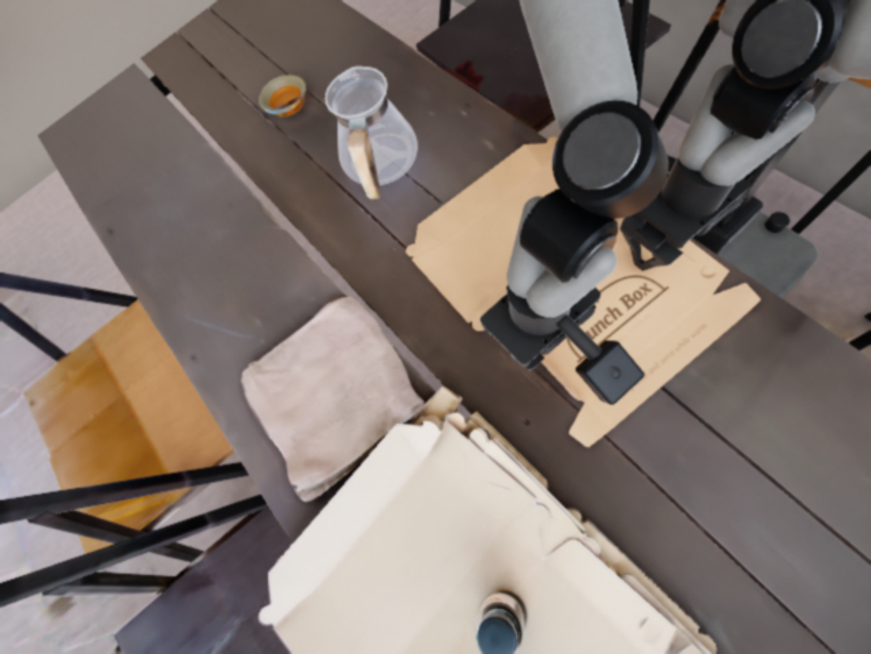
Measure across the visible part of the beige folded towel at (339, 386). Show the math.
Actual size ≈ 18.2 cm
Edge pixels: (271, 439), (392, 346)
Size in pixels = √((392 − 271)² + (439 − 346)²) = 153 px
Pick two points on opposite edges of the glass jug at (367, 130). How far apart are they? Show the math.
Actual size ≈ 10.1 cm
Edge pixels: (337, 147), (401, 113)
Size in pixels = √((401 − 337)² + (147 − 113)²) = 72 px
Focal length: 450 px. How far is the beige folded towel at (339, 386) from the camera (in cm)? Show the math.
Depth = focal length × actual size / size in pixels = 450 × 18.2 / 153 = 53.5 cm
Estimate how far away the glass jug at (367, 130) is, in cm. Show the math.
Depth = focal length × actual size / size in pixels = 450 × 10.1 / 72 = 63.1 cm
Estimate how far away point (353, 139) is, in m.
0.554
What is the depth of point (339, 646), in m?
0.440
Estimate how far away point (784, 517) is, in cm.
43.3
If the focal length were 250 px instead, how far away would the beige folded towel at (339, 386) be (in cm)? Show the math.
Depth = focal length × actual size / size in pixels = 250 × 18.2 / 153 = 29.7 cm
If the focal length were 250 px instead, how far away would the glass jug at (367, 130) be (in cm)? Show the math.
Depth = focal length × actual size / size in pixels = 250 × 10.1 / 72 = 35.1 cm
